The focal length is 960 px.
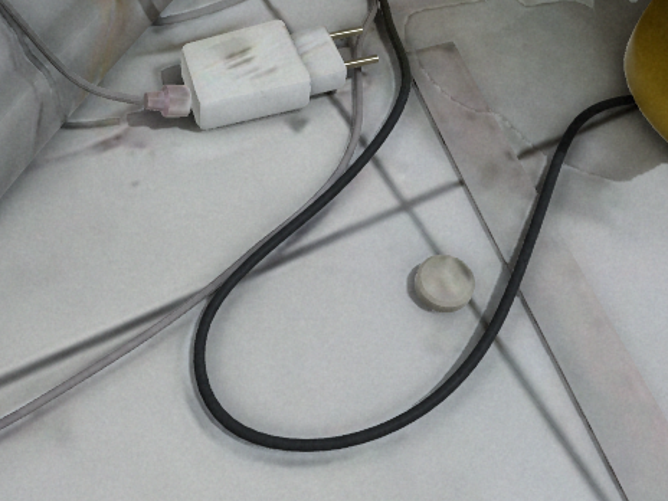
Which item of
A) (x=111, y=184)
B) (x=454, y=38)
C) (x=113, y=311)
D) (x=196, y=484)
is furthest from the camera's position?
(x=454, y=38)

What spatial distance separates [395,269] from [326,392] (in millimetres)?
61

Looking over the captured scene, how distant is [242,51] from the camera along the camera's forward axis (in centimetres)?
41.6

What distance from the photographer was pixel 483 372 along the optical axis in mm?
376

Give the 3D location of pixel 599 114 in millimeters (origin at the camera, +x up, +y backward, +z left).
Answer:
(64, -447, -125)

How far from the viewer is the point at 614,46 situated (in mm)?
470

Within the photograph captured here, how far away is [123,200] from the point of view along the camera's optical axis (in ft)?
1.304

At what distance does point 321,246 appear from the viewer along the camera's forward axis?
39.7cm

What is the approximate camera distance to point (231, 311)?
378mm

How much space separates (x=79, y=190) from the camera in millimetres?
398

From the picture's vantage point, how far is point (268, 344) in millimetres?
373

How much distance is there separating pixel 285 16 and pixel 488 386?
20.4cm

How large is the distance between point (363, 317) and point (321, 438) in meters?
0.054

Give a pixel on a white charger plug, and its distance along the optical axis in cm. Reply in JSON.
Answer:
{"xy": [233, 81], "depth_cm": 40.7}

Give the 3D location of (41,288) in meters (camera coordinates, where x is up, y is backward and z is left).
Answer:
(-0.015, -0.374, 0.114)

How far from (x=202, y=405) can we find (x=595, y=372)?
15.3 centimetres

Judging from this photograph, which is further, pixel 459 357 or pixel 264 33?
pixel 264 33

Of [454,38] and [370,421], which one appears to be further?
[454,38]
